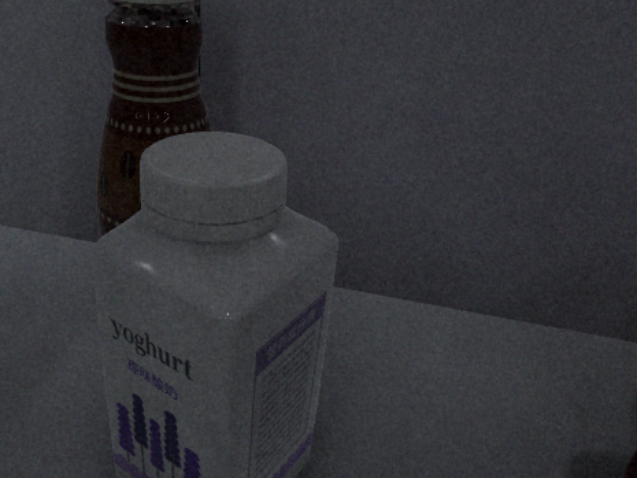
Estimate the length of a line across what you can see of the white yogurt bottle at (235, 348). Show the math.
Real span ≈ 7.0 cm
Endpoints: (100, 331), (322, 359)
Span in pixels = √((322 - 100)² + (359 - 331)²) = 224 px
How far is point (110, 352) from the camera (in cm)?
17.8
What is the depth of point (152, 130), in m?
0.231
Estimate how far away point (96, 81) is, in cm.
31.5
